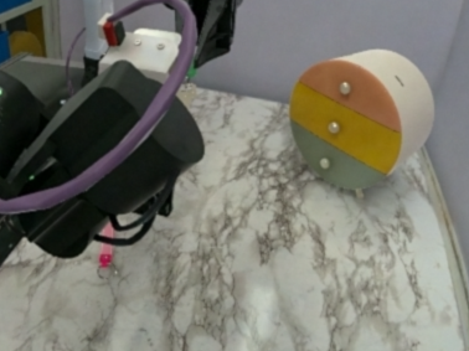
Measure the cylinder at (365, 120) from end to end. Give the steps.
Actual span ≈ 22.9 cm
Opposite edges: (315, 64), (402, 162)
Span in the image = √((402 - 315)² + (162 - 64)²) = 131 px
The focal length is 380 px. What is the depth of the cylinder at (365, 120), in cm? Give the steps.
Distance from the camera = focal length × actual span / span in the image = 380 × 22.9 / 131 = 66.4 cm
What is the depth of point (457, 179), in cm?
71.5
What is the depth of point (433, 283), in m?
0.545
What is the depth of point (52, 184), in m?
0.199
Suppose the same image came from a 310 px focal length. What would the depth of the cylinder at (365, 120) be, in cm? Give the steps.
Distance from the camera = focal length × actual span / span in the image = 310 × 22.9 / 131 = 54.2 cm
